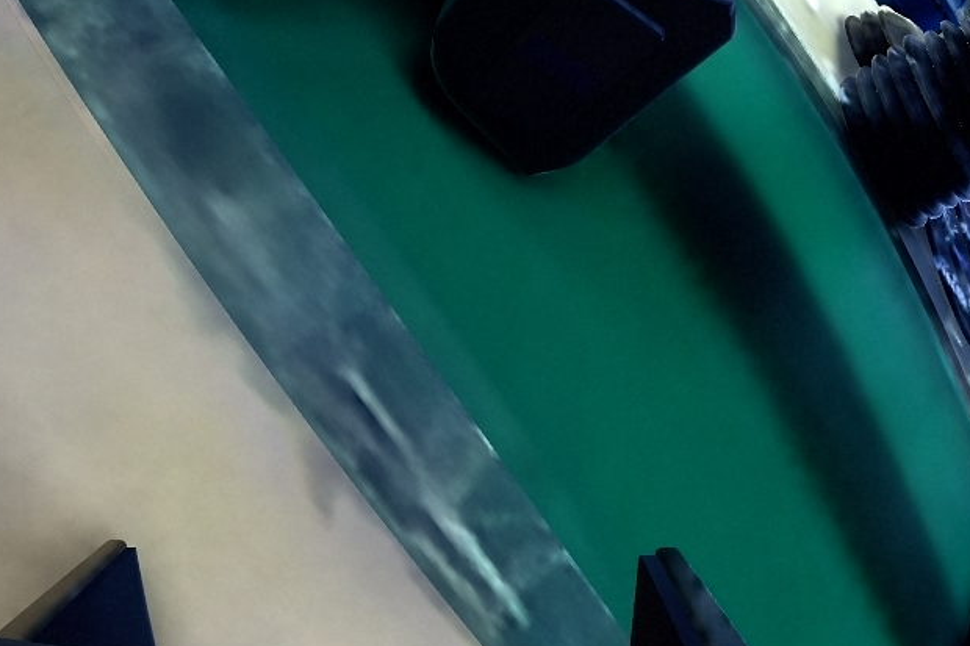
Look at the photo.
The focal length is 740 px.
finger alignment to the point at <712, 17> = 0.084 meters to the right, 0.133 meters up
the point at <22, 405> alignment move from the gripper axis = 0.083 meters to the left, 0.035 meters up
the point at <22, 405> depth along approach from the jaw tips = 0.024 meters
